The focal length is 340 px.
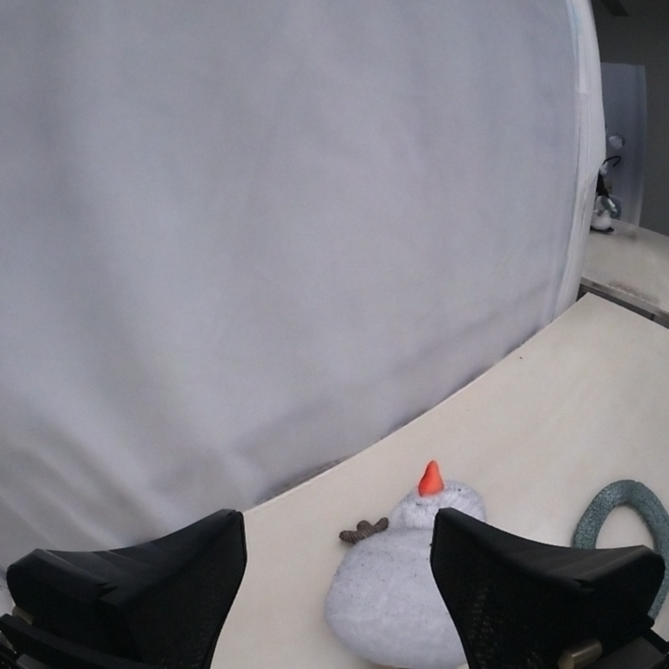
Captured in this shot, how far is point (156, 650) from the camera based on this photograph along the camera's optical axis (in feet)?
0.10

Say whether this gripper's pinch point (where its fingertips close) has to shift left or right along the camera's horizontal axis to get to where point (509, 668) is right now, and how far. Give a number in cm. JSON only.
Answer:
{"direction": "right", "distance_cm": 3.2}

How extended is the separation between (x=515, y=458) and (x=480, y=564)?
42.1 cm

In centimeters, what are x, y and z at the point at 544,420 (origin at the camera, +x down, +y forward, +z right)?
(13.4, 44.5, 32.8)

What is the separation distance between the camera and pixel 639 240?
1174mm

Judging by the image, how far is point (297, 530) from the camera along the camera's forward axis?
358mm

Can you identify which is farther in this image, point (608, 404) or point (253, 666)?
point (608, 404)

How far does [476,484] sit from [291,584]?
0.26 metres

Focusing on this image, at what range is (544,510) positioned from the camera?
32.3cm

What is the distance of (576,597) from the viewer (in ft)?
0.09

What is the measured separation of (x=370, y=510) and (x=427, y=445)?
0.13m

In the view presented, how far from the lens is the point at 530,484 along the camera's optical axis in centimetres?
35.9

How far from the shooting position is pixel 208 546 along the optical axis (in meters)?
0.06

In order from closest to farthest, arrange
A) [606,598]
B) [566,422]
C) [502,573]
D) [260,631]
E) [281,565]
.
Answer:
[606,598], [502,573], [260,631], [281,565], [566,422]

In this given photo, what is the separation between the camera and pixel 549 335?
62.8 centimetres

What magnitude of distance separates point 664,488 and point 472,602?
0.51 meters

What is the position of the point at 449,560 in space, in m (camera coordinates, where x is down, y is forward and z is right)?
(0.063, 0.076, 0.032)

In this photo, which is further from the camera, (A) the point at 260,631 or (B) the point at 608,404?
(B) the point at 608,404

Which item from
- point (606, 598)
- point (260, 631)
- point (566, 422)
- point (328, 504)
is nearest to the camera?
point (606, 598)

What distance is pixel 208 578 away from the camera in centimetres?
6.2

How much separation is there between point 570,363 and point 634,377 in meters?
0.15

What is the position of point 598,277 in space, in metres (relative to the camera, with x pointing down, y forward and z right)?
(-0.184, 0.849, 0.852)

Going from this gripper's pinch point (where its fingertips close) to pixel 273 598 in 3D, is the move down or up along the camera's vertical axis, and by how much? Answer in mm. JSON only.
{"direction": "down", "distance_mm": 221}

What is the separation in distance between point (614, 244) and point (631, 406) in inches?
45.76

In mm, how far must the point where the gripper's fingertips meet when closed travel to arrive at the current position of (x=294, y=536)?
316

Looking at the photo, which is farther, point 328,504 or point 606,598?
point 328,504

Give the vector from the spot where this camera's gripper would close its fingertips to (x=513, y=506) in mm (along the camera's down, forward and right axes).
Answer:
(148, 246, 221)
